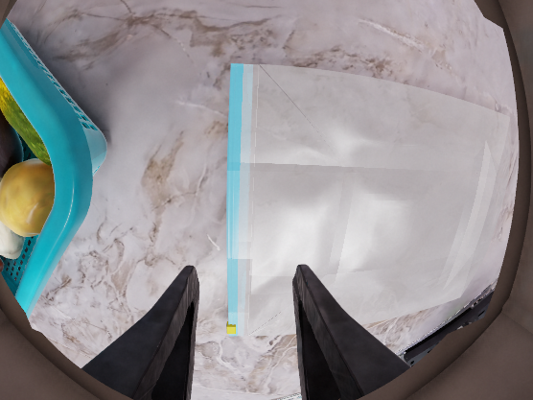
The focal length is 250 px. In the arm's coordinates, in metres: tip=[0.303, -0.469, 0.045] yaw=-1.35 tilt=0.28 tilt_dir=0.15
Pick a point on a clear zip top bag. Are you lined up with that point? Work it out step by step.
Clear zip top bag: pixel (351, 160)
Spot straight below the gripper: (243, 212)
Gap right in the image ≈ 0.076 m
Gap up in the image ≈ 0.035 m
Image right, in the arm's axes = (cos(yaw), sin(yaw)) = (cos(-1.35), sin(-1.35)) = (0.219, -0.976)
Image up, in the arm's axes = (-sin(yaw), cos(yaw)) = (0.976, 0.219)
Move = gap right * image right + gap up * image up = 0.076 * (0.219, -0.976) + 0.035 * (0.976, 0.219) = (0.051, -0.067) m
New position = tip + move = (0.303, -0.469) + (0.051, -0.067) = (0.354, -0.536) m
Distance to move = sqrt(0.051^2 + (-0.067)^2) = 0.084 m
Lined up (within 0.02 m)? 0.084 >= 0.02, so no
